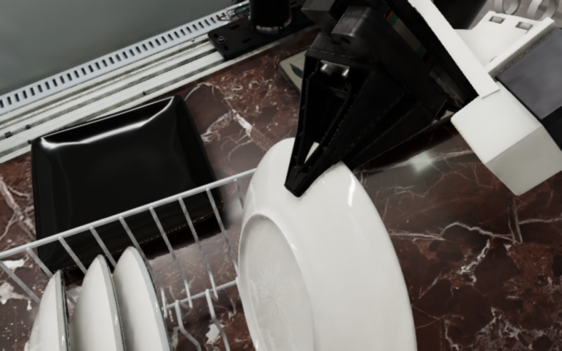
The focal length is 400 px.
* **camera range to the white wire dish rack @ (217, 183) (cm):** 35
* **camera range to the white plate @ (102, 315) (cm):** 23
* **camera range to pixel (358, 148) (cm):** 21
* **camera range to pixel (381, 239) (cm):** 18
